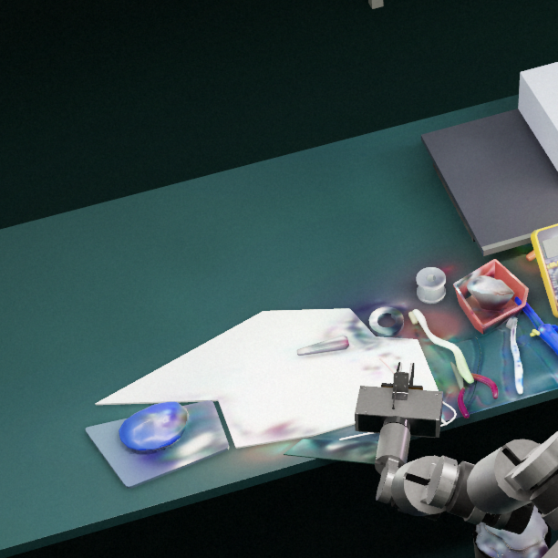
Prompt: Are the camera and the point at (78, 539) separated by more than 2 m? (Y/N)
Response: Y.

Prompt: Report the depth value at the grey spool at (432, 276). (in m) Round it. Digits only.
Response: 2.7

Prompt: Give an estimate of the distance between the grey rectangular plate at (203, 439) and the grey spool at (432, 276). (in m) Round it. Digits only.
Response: 0.6

